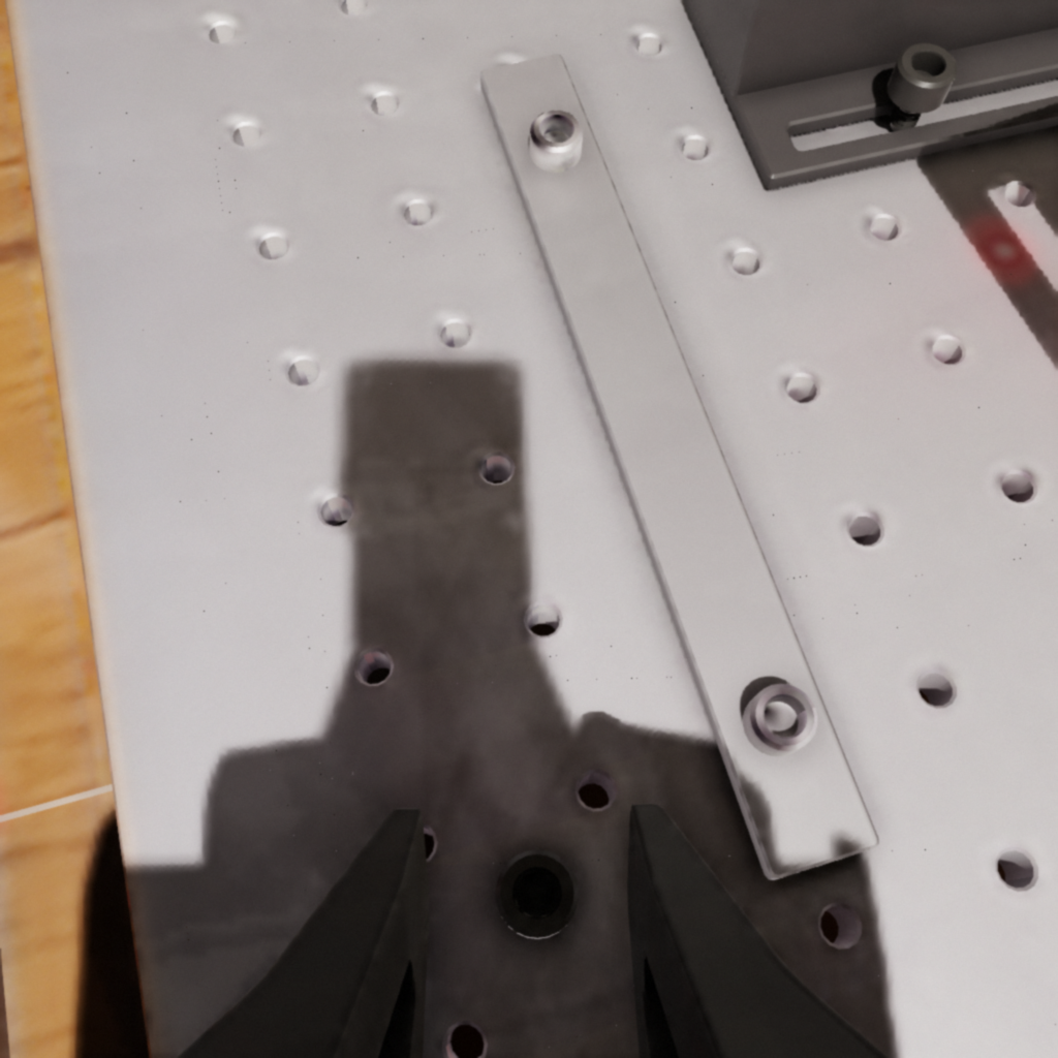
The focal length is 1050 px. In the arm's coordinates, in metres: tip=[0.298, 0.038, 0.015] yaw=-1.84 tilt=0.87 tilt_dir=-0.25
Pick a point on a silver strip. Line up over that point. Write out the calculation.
Silver strip: pixel (586, 242)
Spot straight below the gripper: (530, 860)
Error right in the picture ≈ 0.011 m
Error up in the picture ≈ 0.097 m
Picture right, in the arm's axes = (cos(yaw), sin(yaw)) = (cos(-1.84), sin(-1.84)) = (-0.266, -0.964)
Picture up, in the arm's axes = (-sin(yaw), cos(yaw)) = (0.964, -0.266)
Move = error right × picture right + error up × picture up = 0.011 × (-0.266, -0.964) + 0.097 × (0.964, -0.266) = (0.091, -0.036) m
Target = tip + move = (0.298, 0.038) + (0.091, -0.036) = (0.389, 0.002) m
Distance to move = √(0.091² + (-0.036)²) = 0.098 m
Already lined up (within 0.02 m)? 0.098 ≥ 0.02, so no
